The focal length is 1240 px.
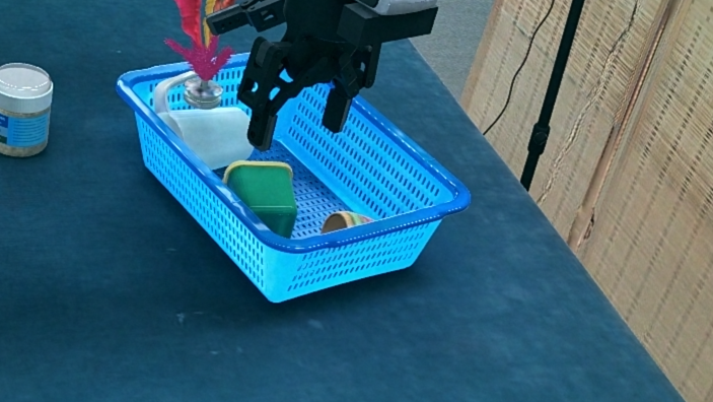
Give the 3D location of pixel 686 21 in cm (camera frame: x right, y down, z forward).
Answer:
(58.0, -31.5, 218.8)

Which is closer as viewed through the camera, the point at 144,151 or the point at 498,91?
the point at 144,151

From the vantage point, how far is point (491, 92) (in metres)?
2.729

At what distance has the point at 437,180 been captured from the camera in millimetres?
1360

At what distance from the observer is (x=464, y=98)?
2827 millimetres

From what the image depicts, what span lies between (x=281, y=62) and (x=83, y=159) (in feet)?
1.408

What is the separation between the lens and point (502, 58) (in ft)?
8.807

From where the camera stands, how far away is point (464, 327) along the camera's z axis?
51.82 inches

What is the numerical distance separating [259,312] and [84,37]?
0.581 metres

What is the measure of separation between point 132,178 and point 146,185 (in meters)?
0.020

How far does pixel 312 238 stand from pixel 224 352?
0.458 feet

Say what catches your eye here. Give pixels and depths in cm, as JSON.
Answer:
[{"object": "blue basket", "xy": [288, 267], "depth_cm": 123.0}, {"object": "colorful feather toy", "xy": [194, 96], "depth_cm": 132.1}, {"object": "clear jar", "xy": [7, 137], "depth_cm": 137.8}]

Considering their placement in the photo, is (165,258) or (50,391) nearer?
(50,391)

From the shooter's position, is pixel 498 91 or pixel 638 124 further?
pixel 498 91

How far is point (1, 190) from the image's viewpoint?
1.340 metres

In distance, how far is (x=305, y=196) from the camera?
1460mm

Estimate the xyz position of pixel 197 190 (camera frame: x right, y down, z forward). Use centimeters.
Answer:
(-16.8, -1.1, 131.8)

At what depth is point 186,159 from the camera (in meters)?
1.272
